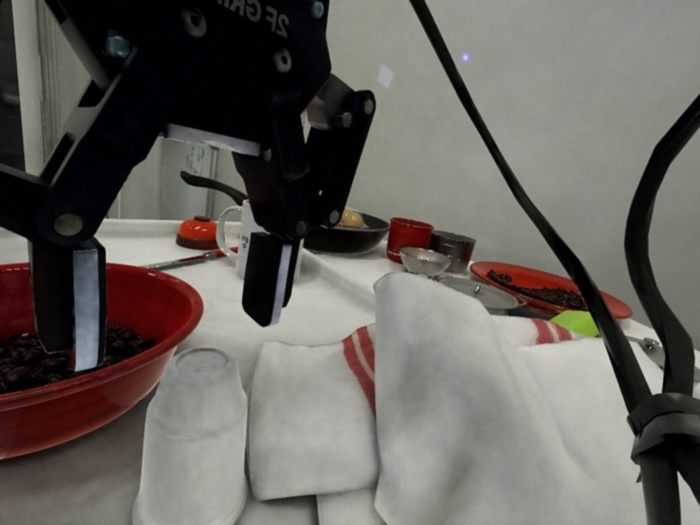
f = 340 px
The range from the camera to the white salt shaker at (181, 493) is 12.6 centimeters.
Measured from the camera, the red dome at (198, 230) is 49.6 centimeters away.
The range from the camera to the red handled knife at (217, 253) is 47.5 centimeters.
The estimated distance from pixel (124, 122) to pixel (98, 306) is 5.0 centimeters.
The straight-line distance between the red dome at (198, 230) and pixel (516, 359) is 45.9 centimeters.
